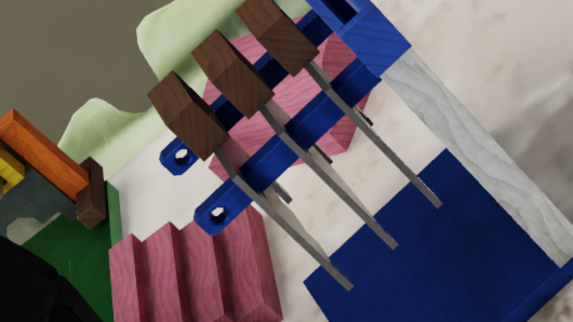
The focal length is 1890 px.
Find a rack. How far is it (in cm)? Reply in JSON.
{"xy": [476, 236], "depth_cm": 83.6}
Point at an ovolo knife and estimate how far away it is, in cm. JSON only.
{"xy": [276, 32], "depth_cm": 75.4}
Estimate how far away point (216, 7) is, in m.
1.917
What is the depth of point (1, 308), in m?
0.756
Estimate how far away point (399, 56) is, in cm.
72.0
